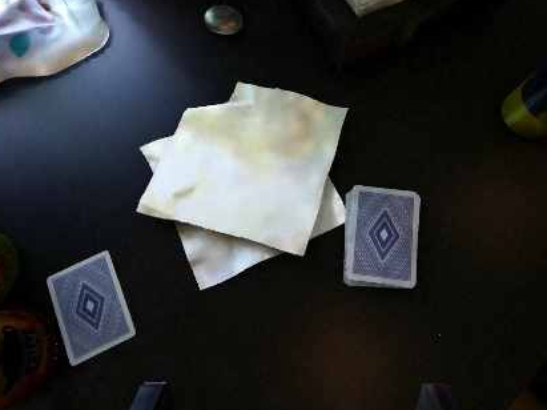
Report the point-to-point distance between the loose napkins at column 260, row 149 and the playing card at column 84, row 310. 227 mm
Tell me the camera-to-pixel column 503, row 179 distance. 274 mm
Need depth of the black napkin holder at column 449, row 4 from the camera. 294 mm
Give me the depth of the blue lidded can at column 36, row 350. 268 mm
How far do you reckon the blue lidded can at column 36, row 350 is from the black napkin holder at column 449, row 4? 517 mm
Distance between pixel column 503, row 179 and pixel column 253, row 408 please 328 mm
